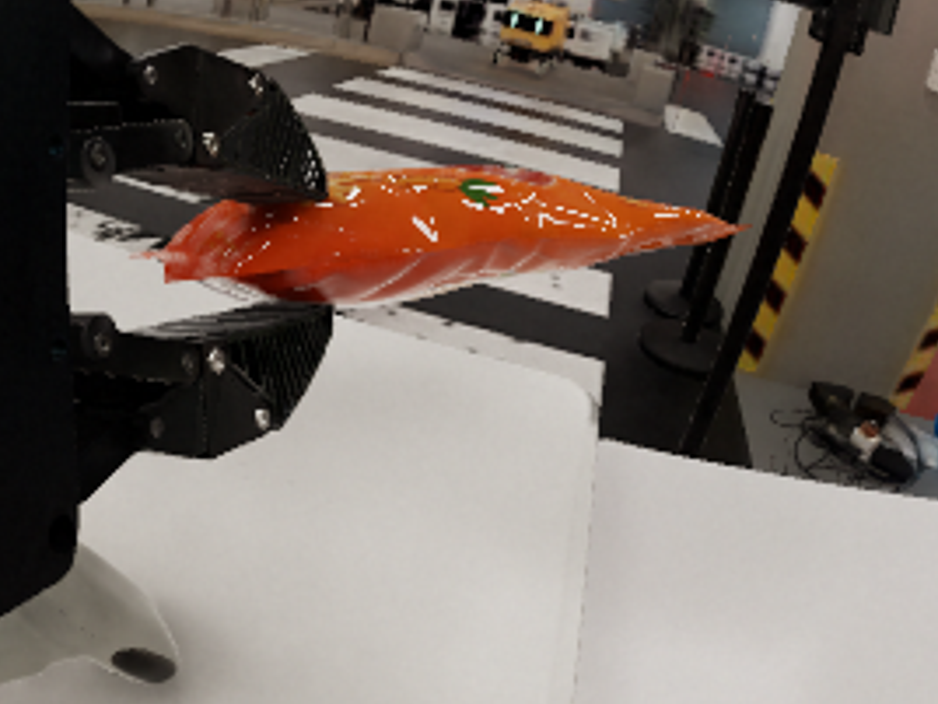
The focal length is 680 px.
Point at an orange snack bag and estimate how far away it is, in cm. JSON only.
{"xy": [372, 225], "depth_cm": 18.2}
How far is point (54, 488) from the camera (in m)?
0.066
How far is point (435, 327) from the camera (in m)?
2.112
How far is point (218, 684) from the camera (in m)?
0.262
